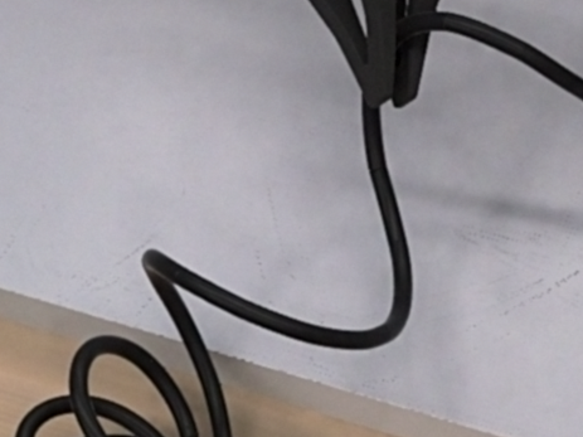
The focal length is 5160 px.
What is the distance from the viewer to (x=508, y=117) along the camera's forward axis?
202.3 cm

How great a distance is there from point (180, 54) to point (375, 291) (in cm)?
15.8

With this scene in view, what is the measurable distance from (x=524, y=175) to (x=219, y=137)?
126mm

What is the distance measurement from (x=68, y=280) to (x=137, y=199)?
0.047 meters

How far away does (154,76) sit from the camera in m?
2.070

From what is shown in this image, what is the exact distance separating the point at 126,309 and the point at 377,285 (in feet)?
0.320

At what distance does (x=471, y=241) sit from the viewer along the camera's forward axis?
1.983 m

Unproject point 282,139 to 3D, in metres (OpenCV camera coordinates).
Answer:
(-0.003, -0.031, 2.036)

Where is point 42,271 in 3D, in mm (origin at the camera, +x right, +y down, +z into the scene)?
(-97, 21, 2009)

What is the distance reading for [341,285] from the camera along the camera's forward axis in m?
1.979

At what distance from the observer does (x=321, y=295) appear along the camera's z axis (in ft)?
6.487

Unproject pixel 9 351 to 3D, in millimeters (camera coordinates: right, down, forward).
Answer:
(-110, 52, 2011)

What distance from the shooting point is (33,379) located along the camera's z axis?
6.561 feet

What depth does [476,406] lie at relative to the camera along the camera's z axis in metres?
1.927

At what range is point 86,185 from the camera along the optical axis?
203.6cm

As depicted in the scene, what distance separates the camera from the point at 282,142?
2034 millimetres
